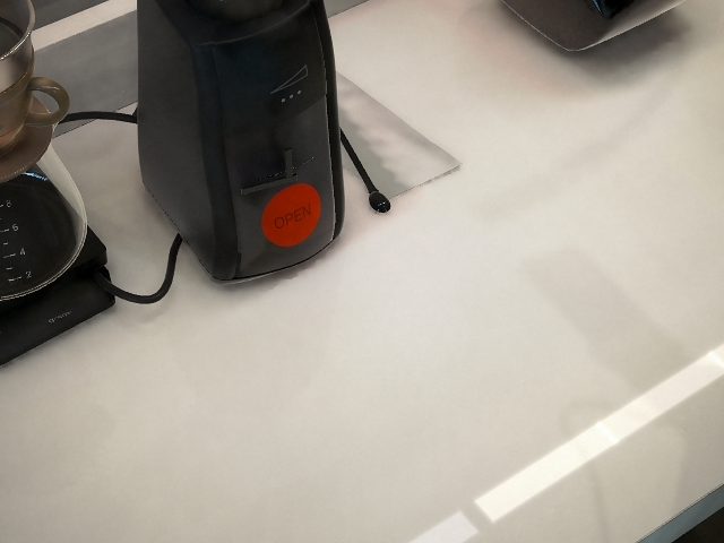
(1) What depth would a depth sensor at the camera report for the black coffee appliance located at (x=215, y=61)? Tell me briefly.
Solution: Roughly 107 centimetres from the viewpoint.
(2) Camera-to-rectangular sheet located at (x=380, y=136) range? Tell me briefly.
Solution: Its depth is about 132 centimetres.
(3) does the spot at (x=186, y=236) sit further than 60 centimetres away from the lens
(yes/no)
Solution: yes
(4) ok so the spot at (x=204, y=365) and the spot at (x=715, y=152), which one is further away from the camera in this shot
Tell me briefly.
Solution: The spot at (x=715, y=152), I'd say.
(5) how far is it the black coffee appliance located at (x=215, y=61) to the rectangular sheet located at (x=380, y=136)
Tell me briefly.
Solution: I get 28 centimetres.
